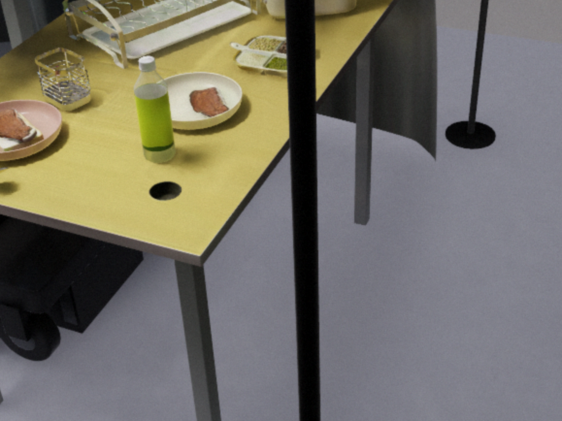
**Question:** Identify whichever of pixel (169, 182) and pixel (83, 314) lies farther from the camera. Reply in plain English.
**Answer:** My answer is pixel (83, 314).

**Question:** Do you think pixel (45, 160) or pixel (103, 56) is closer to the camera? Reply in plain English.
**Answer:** I'd say pixel (45, 160).

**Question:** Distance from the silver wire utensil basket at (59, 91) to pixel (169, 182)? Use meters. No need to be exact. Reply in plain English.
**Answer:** Estimated: 0.4 m.

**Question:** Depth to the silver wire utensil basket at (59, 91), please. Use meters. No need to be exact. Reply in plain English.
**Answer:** Estimated at 1.9 m.

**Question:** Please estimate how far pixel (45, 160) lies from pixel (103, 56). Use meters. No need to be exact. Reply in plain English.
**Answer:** The distance is about 0.4 m.

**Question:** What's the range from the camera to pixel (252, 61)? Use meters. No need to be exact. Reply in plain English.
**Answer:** About 2.0 m from the camera.

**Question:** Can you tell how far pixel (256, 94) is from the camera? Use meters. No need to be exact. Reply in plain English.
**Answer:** I'd say 1.9 m.

